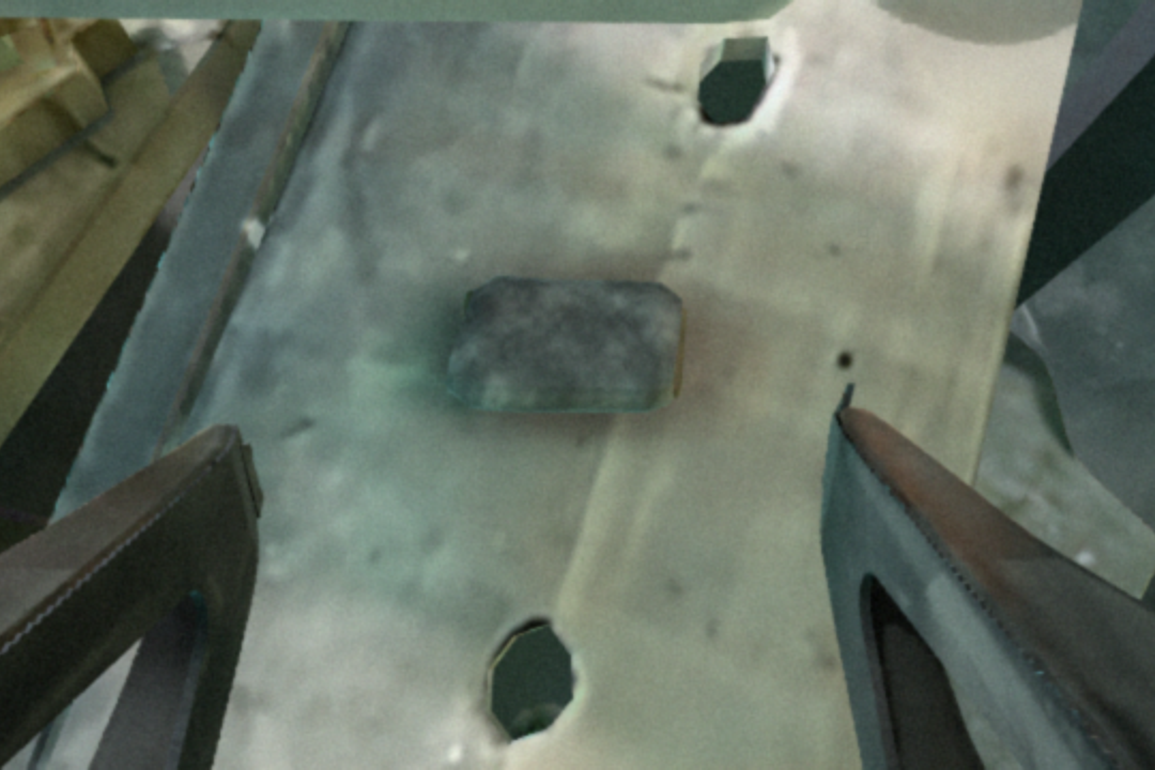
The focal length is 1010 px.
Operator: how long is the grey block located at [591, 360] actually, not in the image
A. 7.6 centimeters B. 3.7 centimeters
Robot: B. 3.7 centimeters
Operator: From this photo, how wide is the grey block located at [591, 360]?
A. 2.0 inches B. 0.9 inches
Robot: B. 0.9 inches
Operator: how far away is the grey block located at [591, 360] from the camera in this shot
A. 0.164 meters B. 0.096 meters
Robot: A. 0.164 meters
